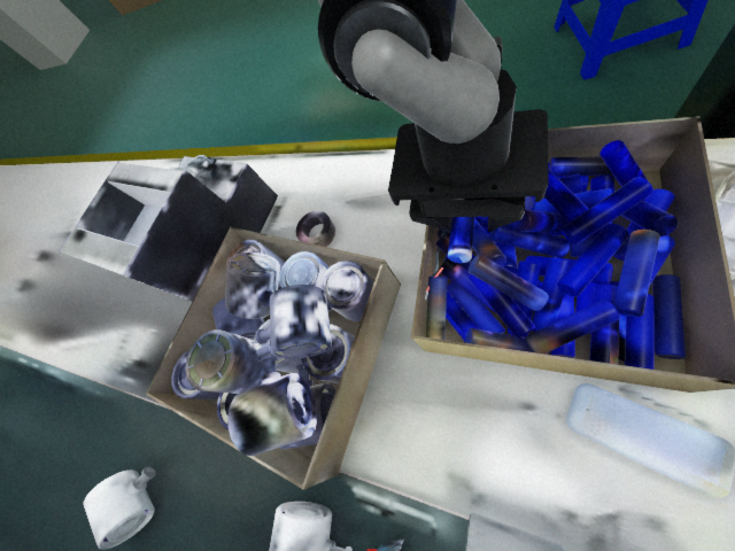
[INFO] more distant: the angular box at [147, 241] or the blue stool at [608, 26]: the blue stool
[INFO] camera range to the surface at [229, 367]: 0.28 meters
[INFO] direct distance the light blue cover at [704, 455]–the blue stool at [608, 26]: 1.34 meters
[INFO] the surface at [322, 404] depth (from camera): 0.30 meters
